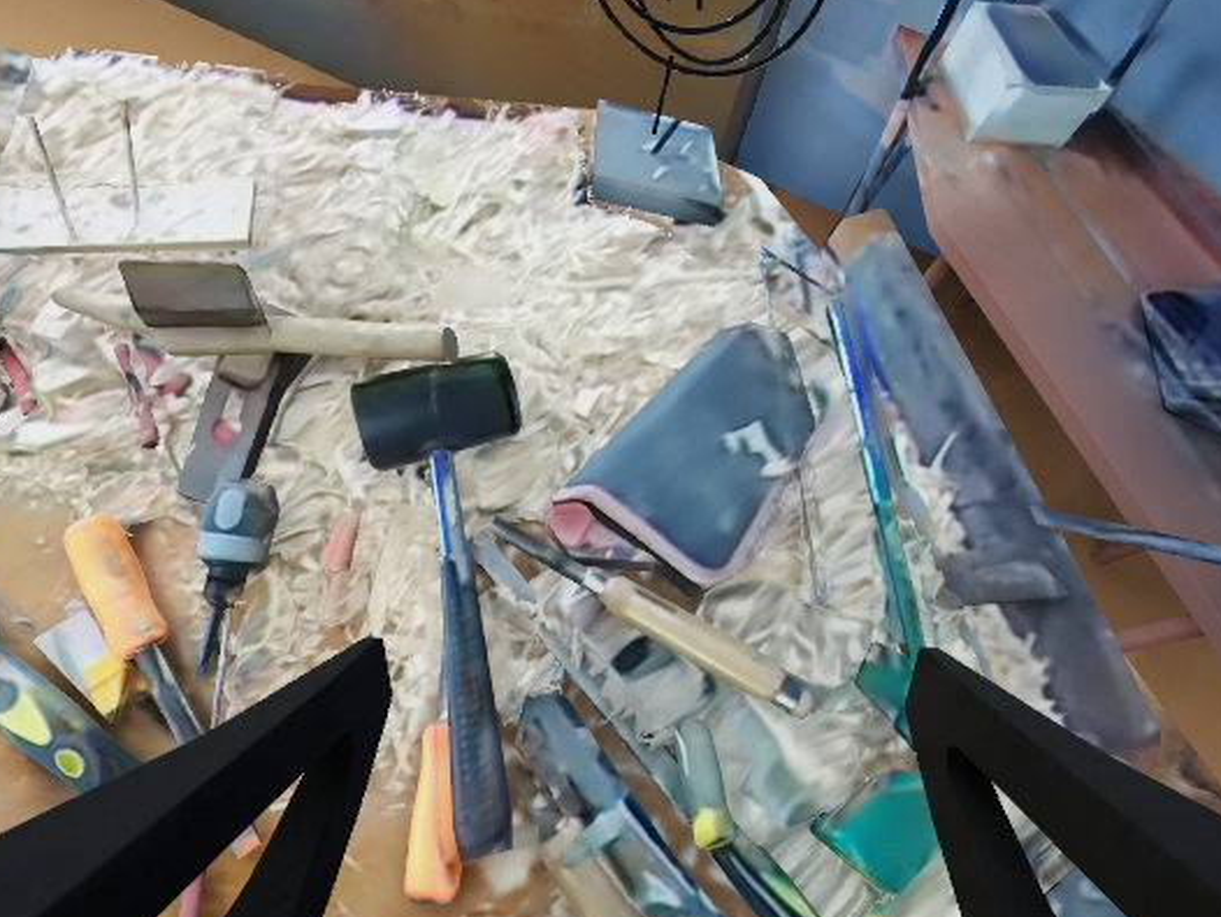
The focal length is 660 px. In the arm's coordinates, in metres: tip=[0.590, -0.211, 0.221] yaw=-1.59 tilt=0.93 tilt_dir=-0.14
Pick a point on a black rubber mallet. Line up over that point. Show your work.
Black rubber mallet: at (460, 402)
Going straight down, the gripper lands at: (557, 750)
Gap right in the image ≈ -0.078 m
Gap up in the image ≈ 0.186 m
Image right, in the arm's axes = (cos(yaw), sin(yaw)) = (cos(-1.59), sin(-1.59)) = (-0.019, -1.000)
Image up, in the arm's axes = (-sin(yaw), cos(yaw)) = (1.000, -0.019)
Move = gap right * image right + gap up * image up = -0.078 * (-0.019, -1.000) + 0.186 * (1.000, -0.019) = (0.187, 0.074) m
New position = tip + move = (0.590, -0.211) + (0.187, 0.074) = (0.777, -0.137) m
Distance to move = sqrt(0.187^2 + 0.074^2) = 0.201 m
Lined up before the move (within 0.02 m)? 0.201 >= 0.02, so no
